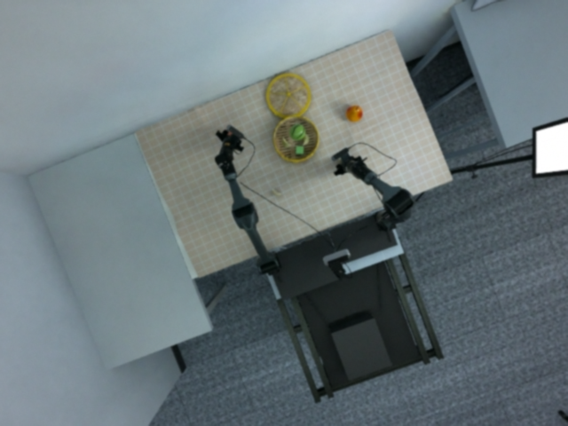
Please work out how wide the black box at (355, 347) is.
Maybe 0.23 meters.
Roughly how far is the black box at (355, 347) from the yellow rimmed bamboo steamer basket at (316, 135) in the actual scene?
Somewhere around 1.07 meters.
